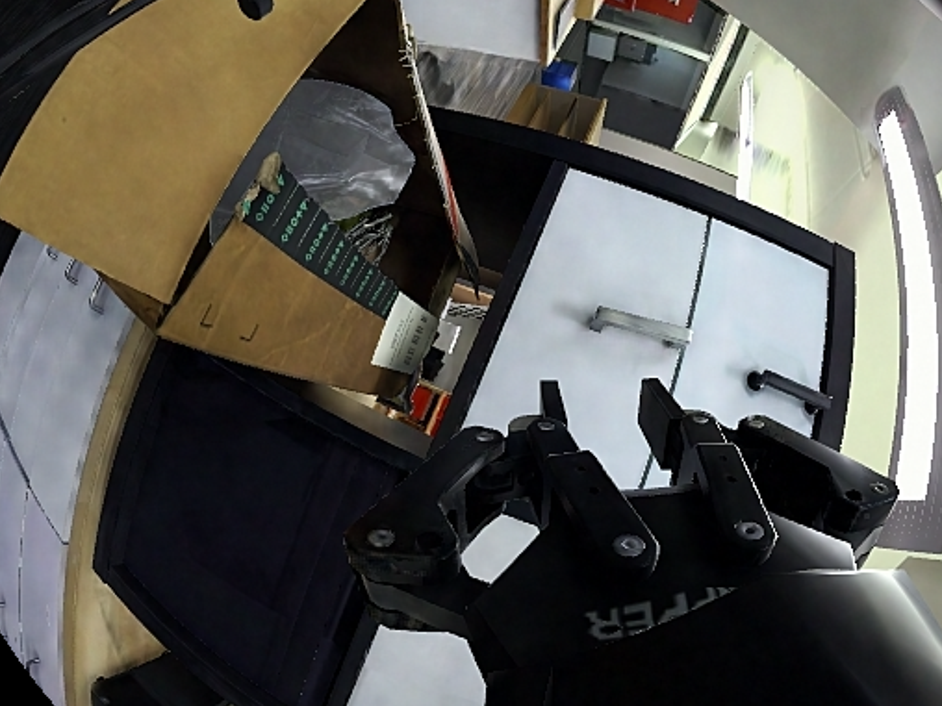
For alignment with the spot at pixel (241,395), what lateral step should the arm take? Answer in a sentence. The side-to-side move that centers the gripper on the spot at pixel (241,395) is 33.0 centimetres left.
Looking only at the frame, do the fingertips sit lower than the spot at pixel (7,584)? No.
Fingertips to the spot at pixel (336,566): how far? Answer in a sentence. Distance from the claw tips to the spot at pixel (336,566) is estimated at 32.3 centimetres.
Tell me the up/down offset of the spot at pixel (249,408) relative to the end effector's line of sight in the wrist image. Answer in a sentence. Aligning the fingers with the spot at pixel (249,408), as seen in the wrist camera, takes a vertical move of 11.1 centimetres down.
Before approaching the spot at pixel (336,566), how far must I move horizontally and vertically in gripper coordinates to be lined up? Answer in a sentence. Aligning the claw with the spot at pixel (336,566) in the gripper's frame takes 20.2 centimetres left and 23.2 centimetres down.
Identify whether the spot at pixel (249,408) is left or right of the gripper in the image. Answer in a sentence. From the hand's current position, the spot at pixel (249,408) is to the left.
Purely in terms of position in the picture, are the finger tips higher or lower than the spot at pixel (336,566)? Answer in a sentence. The finger tips are higher in the picture.
